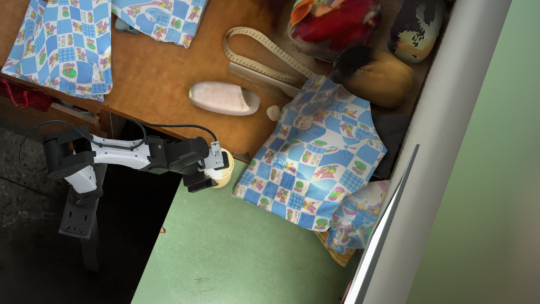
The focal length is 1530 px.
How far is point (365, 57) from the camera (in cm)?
403.8
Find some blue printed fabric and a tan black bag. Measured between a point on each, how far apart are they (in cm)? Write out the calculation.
Blue printed fabric: at (66, 60), depth ~ 401.1 cm
Tan black bag: at (376, 70), depth ~ 403.3 cm
Gap in the image plane ~ 81.4 cm
Depth gap = 403.3 - 401.1 = 2.2 cm
Distance = sqrt(gap in the image plane**2 + depth gap**2) = sqrt(81.4**2 + 2.2**2) = 81.4 cm
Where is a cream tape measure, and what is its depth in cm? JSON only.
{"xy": [252, 33], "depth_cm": 415.3}
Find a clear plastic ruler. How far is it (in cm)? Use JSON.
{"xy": [243, 70], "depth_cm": 412.1}
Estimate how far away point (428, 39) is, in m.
4.021
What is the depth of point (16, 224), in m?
4.701
